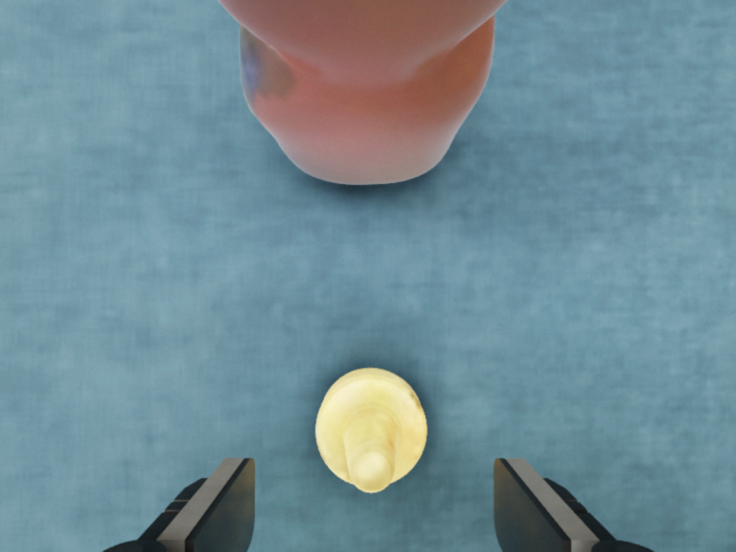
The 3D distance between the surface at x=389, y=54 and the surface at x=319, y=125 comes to 3 cm.
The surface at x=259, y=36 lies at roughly 7 cm from the camera.
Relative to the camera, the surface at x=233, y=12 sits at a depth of 7 cm.
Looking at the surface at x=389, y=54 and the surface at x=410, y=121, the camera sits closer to the surface at x=389, y=54.
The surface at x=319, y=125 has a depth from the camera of 10 cm.
